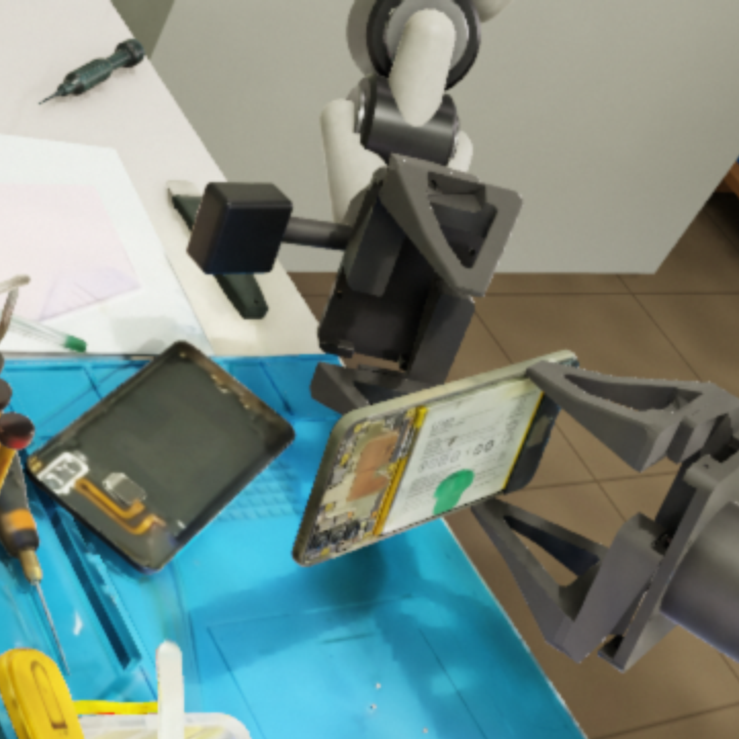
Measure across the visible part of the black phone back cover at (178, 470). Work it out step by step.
True size ~ 8.5 cm
Edges: (105, 395), (218, 512)
Size in pixels = sqrt((218 - 105)**2 + (512 - 395)**2) = 163 px
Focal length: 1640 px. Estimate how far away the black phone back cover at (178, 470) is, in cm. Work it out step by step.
Depth = focal length * true size / size in pixels = 1640 * 8.5 / 163 = 85.5 cm
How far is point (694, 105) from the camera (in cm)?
246.1
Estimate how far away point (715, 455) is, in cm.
69.6
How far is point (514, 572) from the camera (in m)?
0.724
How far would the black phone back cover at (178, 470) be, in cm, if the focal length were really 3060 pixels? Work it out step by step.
Depth = focal length * true size / size in pixels = 3060 * 8.5 / 163 = 159.6 cm
